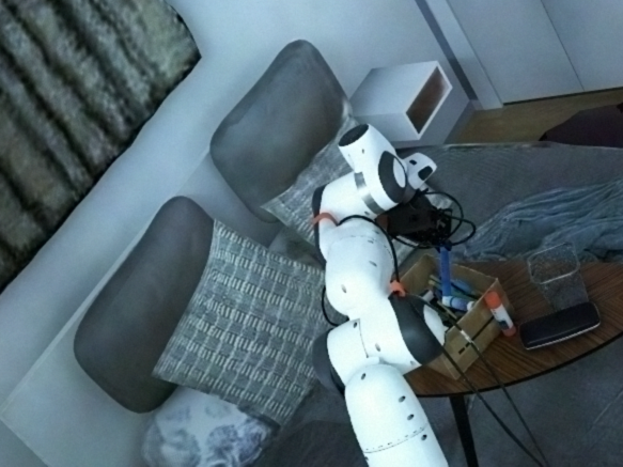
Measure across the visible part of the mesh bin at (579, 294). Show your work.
Physical span ≈ 9.2 cm
Opposite edges: (533, 285), (579, 270)
Span in the image = √((579 − 533)² + (285 − 270)²) = 48 px
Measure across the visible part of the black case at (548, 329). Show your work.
Physical span ≈ 15.9 cm
Opposite edges: (520, 339), (598, 312)
Span in the image = √((598 − 520)² + (339 − 312)²) = 83 px
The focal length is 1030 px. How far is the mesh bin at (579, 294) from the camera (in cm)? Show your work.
Distance = focal length × physical span / span in the image = 1030 × 9.2 / 48 = 197.4 cm
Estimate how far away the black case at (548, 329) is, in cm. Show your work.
Distance = focal length × physical span / span in the image = 1030 × 15.9 / 83 = 197.3 cm
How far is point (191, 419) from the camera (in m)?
2.96
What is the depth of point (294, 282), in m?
2.89
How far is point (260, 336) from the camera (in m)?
2.83
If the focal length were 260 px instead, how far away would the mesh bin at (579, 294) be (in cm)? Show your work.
Distance = focal length × physical span / span in the image = 260 × 9.2 / 48 = 49.8 cm
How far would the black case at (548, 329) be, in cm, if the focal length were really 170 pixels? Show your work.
Distance = focal length × physical span / span in the image = 170 × 15.9 / 83 = 32.6 cm
